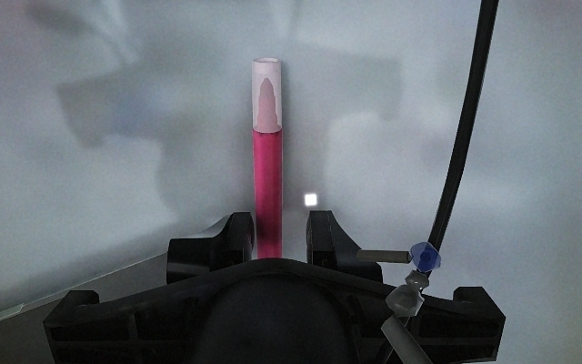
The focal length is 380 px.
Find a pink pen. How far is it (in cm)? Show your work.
Pixel: (273, 176)
Opposite edges: (254, 193), (282, 193)
Span in the image = 282 − 254 = 28 px
Actual span ≈ 1.5 cm
Depth = focal length × actual span / span in the image = 380 × 1.5 / 28 = 20.4 cm
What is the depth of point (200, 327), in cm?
11.7
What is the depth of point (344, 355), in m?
0.104
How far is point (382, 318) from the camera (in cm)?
13.8
